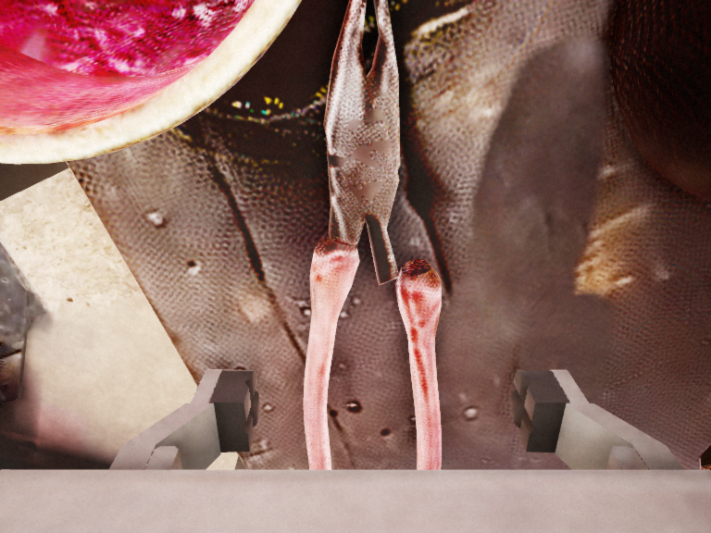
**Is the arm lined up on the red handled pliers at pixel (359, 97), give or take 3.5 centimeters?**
no

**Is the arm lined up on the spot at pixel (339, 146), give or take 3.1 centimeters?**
no

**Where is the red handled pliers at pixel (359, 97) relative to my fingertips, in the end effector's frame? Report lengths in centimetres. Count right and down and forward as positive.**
[-0.8, -8.0, 4.6]

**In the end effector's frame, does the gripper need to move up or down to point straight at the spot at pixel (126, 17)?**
up

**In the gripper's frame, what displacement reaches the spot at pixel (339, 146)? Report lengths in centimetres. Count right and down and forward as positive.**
[-1.5, -6.4, 4.4]

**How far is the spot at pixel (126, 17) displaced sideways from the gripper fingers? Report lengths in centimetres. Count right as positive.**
-7.0

